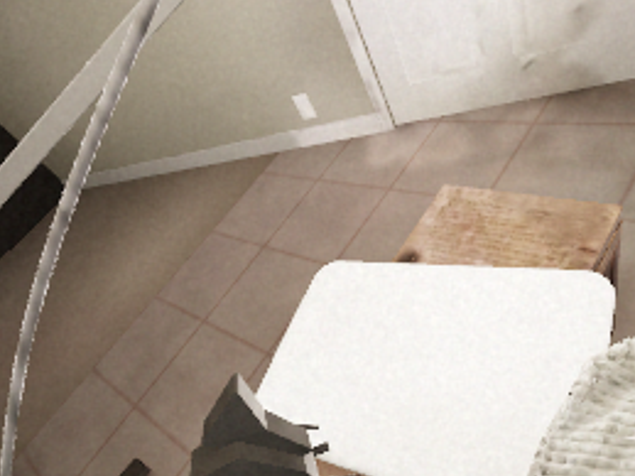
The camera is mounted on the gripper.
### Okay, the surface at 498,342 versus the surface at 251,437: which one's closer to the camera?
the surface at 251,437

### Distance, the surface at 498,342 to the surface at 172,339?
about 56.0 in

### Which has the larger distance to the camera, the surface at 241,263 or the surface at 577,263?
the surface at 241,263

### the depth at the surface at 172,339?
about 71.9 in

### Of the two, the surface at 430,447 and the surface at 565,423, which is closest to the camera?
the surface at 565,423

